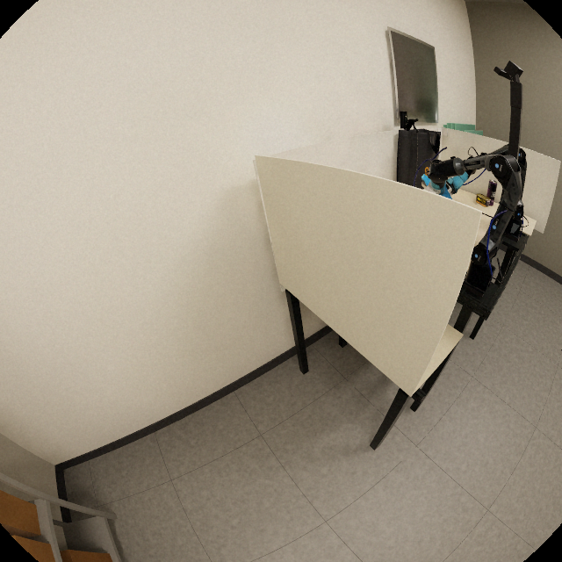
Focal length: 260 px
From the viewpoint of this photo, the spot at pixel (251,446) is 118.3 cm away.
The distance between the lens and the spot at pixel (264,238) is 110.4 cm.
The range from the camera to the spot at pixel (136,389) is 108.0 cm.
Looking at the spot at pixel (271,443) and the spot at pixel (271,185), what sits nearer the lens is the spot at pixel (271,185).
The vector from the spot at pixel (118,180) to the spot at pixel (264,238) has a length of 64.4 cm.
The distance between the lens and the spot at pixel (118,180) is 67.4 cm.
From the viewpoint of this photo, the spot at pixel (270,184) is 78.7 cm away.
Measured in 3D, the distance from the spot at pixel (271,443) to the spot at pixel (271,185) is 124.9 cm.
